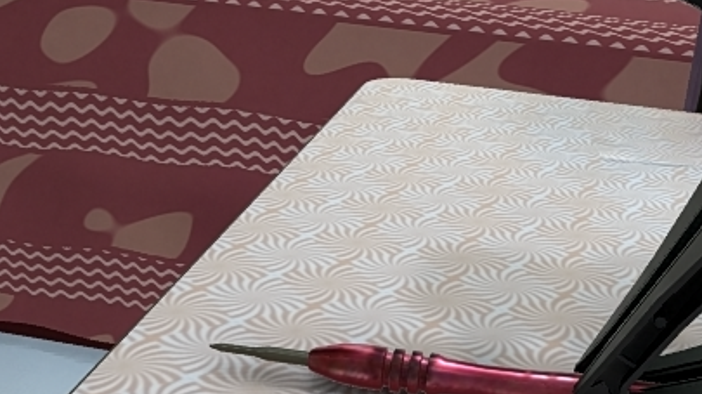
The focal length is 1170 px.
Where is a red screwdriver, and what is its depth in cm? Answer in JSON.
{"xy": [482, 377], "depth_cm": 28.7}
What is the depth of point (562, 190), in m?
0.445
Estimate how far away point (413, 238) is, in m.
0.390
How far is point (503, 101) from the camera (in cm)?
55.4
